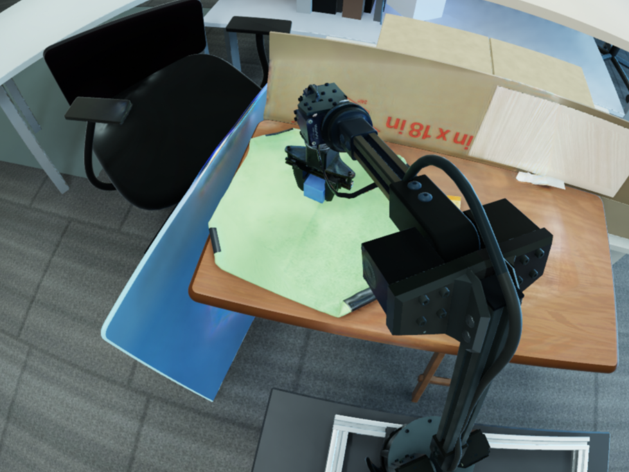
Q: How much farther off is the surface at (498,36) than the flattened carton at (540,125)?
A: About 71.1 centimetres.
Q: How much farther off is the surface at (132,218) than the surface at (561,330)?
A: About 91.2 centimetres.
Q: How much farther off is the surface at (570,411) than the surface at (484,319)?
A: About 88.1 centimetres.
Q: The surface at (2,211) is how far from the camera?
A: It's roughly 144.0 centimetres from the lens.
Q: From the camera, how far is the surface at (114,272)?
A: The surface at (114,272) sits about 131.7 centimetres away.
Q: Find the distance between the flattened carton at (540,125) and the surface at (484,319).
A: The distance is about 51.9 centimetres.
